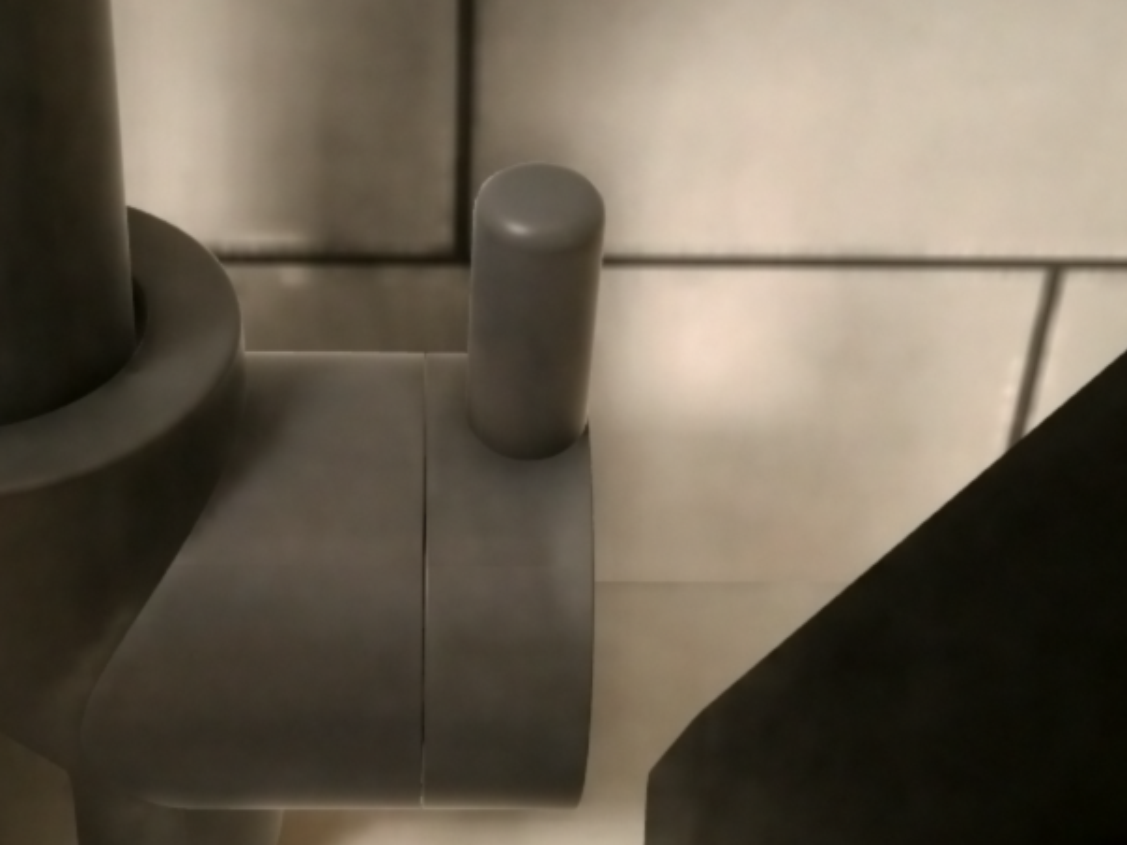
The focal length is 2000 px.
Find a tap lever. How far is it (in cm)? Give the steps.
Location: (481, 670)
Endpoints: (424, 483), (592, 488)
Size in the image = √((592 − 424)² + (488 − 483)²) = 168 px
Actual size ≈ 1.1 cm
Distance = focal length × actual size ÷ size in the image = 2000 × 1.1 ÷ 168 = 13.1 cm
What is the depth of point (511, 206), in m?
0.120
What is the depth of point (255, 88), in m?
0.152
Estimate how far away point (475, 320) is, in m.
0.126
